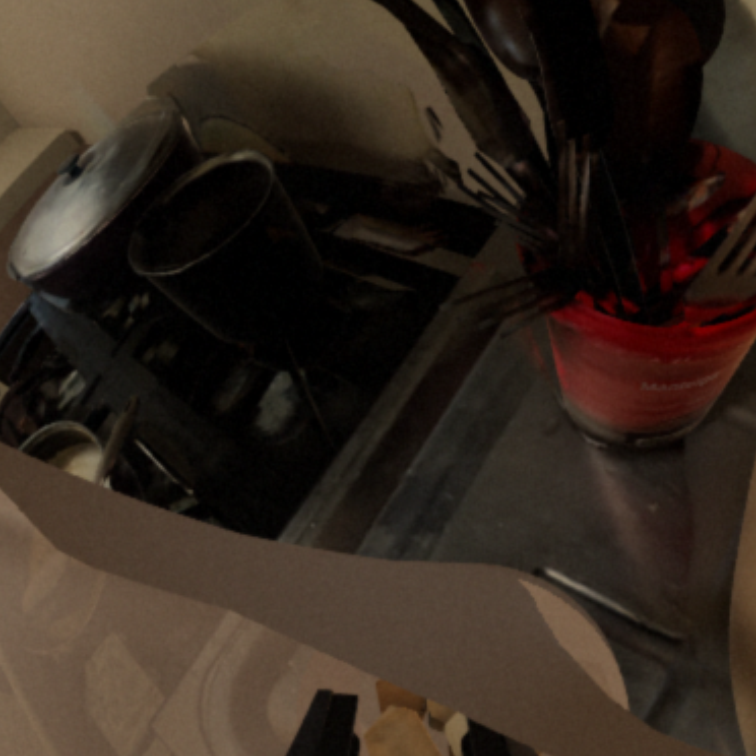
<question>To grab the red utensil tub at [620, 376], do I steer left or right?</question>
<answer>Right, that's it.</answer>
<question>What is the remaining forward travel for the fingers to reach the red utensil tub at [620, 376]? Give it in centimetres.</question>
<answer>4.4 centimetres in the pointing direction.</answer>
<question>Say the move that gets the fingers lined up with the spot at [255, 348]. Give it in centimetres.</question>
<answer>15.7 centimetres to the left and 16.1 centimetres up should do it.</answer>
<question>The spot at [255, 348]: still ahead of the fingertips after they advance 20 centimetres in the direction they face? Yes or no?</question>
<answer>yes</answer>
